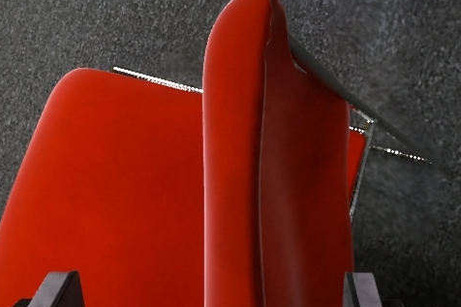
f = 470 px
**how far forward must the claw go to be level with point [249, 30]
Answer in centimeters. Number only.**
3.7

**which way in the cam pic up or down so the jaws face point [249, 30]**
up

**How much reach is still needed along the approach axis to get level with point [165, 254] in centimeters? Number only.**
30.4

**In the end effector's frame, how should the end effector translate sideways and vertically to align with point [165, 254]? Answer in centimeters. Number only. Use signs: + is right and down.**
-9.6, +25.5

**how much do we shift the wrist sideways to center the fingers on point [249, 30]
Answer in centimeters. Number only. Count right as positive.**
+0.8

